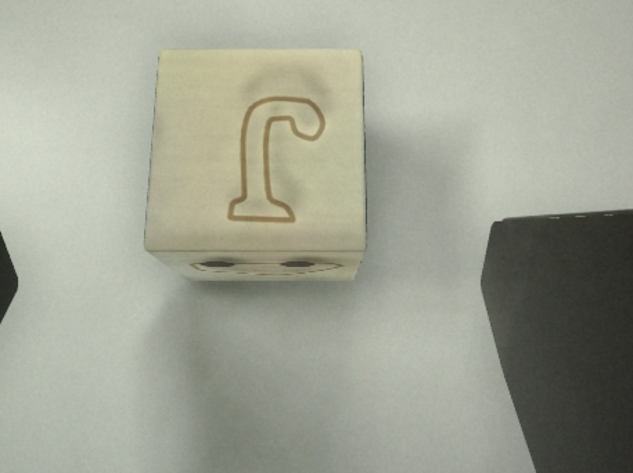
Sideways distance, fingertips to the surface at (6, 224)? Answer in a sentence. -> The left/right displacement of the surface at (6, 224) relative to the tool tip is 4.5 centimeters left.
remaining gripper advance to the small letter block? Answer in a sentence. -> In the gripper's forward direction, the gap from the tips to the small letter block measures 1.0 centimeters.
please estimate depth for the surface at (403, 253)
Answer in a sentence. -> In camera coordinates, the surface at (403, 253) has a depth of 11.6 centimeters.
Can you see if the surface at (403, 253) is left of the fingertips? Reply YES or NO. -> NO
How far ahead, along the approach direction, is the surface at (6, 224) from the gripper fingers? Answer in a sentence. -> Along the gripper's pointing direction, the surface at (6, 224) lies ahead of the fingertips by 2.3 centimeters.
